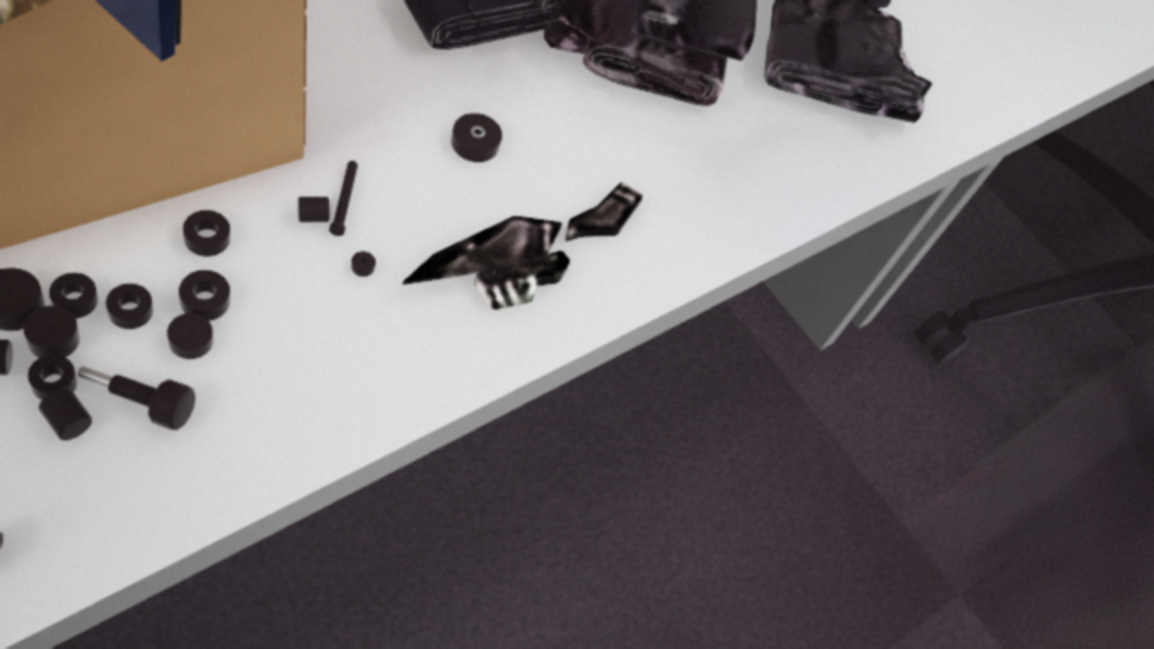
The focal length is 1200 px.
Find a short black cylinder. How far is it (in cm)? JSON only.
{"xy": [196, 344], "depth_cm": 54.0}
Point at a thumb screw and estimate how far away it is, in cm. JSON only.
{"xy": [161, 404], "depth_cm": 51.2}
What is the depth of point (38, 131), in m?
0.508
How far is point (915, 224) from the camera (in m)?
1.301
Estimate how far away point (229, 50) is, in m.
0.528
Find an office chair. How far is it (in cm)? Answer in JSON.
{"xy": [1118, 278], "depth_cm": 152.0}
